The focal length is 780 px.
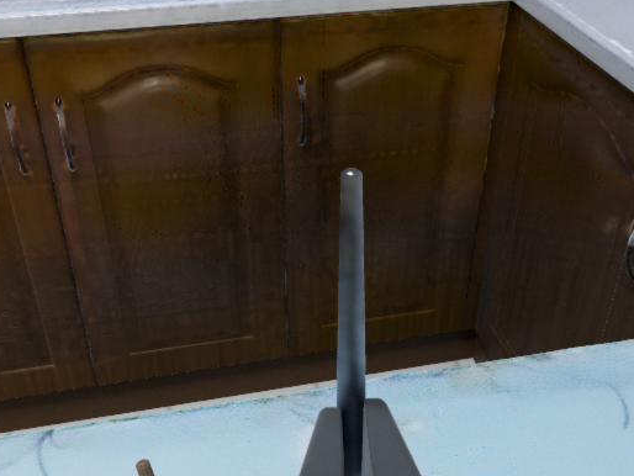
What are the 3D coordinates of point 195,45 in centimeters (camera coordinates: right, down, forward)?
(-17.6, -28.0, 112.1)

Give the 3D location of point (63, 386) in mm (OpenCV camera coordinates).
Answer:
(-465, 273, 1429)

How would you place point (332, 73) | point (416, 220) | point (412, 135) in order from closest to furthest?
point (332, 73), point (412, 135), point (416, 220)

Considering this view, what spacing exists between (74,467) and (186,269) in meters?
0.860

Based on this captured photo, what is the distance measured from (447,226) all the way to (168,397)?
63.6cm

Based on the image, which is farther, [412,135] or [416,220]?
[416,220]

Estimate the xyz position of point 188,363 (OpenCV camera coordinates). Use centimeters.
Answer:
(-24.2, 23.5, 146.3)

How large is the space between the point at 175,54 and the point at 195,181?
0.215m

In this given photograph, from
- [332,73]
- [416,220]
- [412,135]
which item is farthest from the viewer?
[416,220]

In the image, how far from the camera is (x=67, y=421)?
1.504 m

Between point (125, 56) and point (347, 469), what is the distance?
106.1cm

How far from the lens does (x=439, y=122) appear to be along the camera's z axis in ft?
4.215

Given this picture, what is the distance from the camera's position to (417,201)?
1.366 m

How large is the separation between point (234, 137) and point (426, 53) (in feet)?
1.076

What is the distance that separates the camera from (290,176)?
1.281 m

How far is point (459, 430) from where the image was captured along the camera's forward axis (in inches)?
20.28

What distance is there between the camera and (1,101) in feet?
3.631

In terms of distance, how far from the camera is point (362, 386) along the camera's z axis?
0.402 feet

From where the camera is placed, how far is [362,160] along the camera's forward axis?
4.245ft

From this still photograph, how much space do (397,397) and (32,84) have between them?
79.8 cm

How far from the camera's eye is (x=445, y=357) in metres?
1.635
